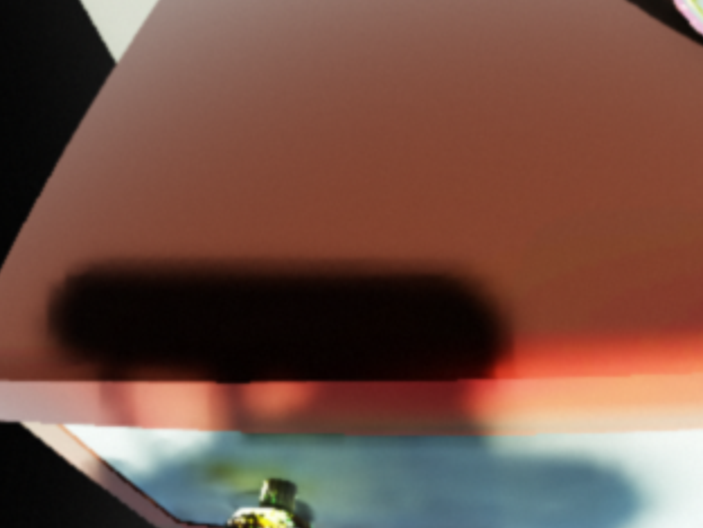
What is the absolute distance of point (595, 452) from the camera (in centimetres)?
20.8

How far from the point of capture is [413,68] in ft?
0.869

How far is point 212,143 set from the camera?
0.267 metres

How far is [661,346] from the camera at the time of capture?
161 millimetres

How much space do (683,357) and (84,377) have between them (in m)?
0.174

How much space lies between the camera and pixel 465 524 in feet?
0.901

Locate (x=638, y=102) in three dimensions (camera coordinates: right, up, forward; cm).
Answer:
(9.9, 5.7, 22.1)

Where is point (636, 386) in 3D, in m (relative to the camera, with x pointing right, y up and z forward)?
(0.072, -0.030, 0.162)

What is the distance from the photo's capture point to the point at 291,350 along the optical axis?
19.0 centimetres

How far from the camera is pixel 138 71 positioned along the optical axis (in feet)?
1.082

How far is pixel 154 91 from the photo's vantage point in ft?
1.017

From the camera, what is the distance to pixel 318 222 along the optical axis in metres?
0.221

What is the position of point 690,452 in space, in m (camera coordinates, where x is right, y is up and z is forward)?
(0.112, -0.059, 0.201)

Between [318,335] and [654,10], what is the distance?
0.196 metres
